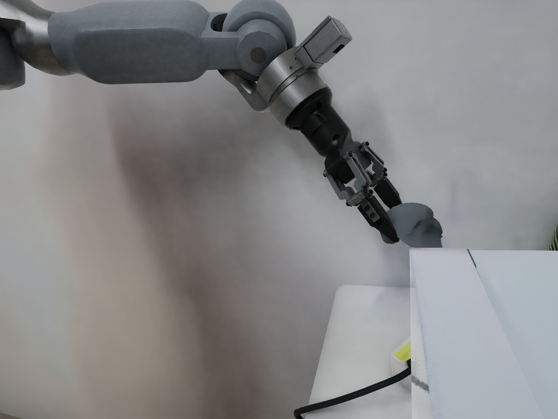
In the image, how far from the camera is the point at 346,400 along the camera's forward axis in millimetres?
357

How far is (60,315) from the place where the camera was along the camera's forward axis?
0.969 metres

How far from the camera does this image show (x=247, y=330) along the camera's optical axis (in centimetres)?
74.9

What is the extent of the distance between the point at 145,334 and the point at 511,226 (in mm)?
869

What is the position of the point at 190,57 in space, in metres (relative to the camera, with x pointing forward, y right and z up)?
(0.380, -0.104, 0.179)

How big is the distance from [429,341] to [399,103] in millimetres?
434

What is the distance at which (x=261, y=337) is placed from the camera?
74.4 centimetres

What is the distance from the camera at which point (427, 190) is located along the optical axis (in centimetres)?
51.5

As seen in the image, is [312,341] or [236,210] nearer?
[236,210]

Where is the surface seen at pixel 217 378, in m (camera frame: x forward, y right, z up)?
(0.846, -0.162, -0.442)

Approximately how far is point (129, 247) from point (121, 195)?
0.433 feet

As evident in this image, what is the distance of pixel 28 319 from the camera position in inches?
40.88

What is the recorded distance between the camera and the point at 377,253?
1.902 feet

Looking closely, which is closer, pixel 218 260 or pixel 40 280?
pixel 218 260

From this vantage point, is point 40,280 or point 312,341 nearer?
point 312,341

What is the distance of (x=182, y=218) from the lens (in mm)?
691

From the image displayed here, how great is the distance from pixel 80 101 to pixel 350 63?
1.789ft
